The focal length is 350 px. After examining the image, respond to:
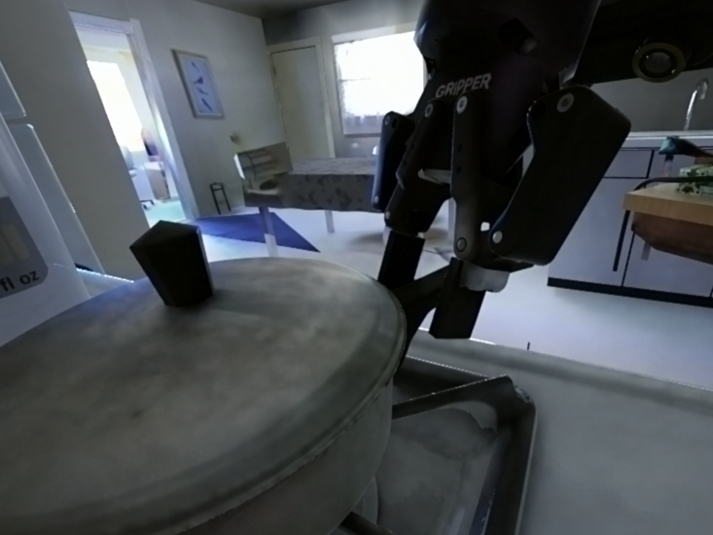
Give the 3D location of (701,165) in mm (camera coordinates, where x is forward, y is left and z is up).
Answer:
(496, -567, 165)

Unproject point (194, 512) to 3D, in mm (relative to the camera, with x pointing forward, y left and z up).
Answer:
(83, 35, -56)

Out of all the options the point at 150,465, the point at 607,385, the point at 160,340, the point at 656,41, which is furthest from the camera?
the point at 607,385

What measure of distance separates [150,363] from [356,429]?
0.213ft

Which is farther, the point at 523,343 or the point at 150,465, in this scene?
the point at 523,343

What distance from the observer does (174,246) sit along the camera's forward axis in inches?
5.12

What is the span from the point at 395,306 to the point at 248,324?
0.200 ft

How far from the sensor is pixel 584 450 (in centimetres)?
16.3

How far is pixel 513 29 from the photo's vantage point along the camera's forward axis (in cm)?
13.1

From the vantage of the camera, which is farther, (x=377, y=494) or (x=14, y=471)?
(x=377, y=494)

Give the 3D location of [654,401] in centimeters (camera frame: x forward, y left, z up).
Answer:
(18.2, -18.1, -8.2)

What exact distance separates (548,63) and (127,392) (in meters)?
0.175

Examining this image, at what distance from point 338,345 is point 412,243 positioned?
0.100 m

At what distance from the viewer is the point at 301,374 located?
108 millimetres

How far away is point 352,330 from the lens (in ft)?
0.418

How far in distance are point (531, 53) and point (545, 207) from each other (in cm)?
6.0

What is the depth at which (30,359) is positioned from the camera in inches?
4.99

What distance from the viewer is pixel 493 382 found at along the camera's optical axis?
0.183 m

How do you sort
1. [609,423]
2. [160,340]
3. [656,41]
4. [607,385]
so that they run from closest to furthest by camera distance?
[160,340] < [656,41] < [609,423] < [607,385]

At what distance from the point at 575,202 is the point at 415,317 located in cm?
9.3

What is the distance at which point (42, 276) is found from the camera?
27.0cm

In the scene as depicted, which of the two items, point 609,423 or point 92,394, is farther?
point 609,423

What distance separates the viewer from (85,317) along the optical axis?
0.146m
